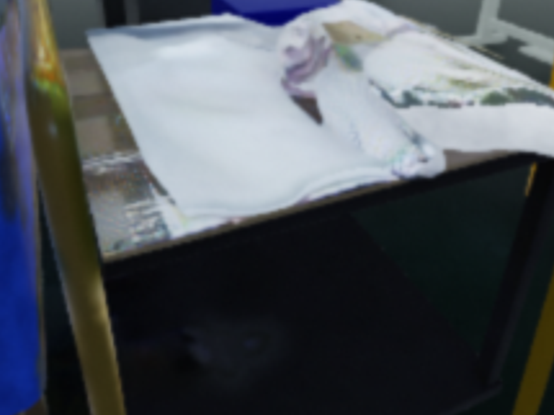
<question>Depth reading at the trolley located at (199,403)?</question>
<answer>By my estimate, the trolley located at (199,403) is 0.749 m from the camera.</answer>
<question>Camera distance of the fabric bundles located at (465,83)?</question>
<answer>From the viewpoint of this photo, the fabric bundles located at (465,83) are 0.439 m away.</answer>
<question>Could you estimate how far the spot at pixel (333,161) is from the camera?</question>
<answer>The distance between the lens and the spot at pixel (333,161) is 0.457 m.</answer>
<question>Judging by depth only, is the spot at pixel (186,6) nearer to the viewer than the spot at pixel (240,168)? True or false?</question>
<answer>false</answer>
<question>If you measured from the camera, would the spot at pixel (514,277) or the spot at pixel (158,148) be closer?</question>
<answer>Between the spot at pixel (514,277) and the spot at pixel (158,148), the one that comes first in depth is the spot at pixel (158,148).</answer>
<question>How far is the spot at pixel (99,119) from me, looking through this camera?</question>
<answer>The distance from the camera to the spot at pixel (99,119) is 0.527 m.</answer>
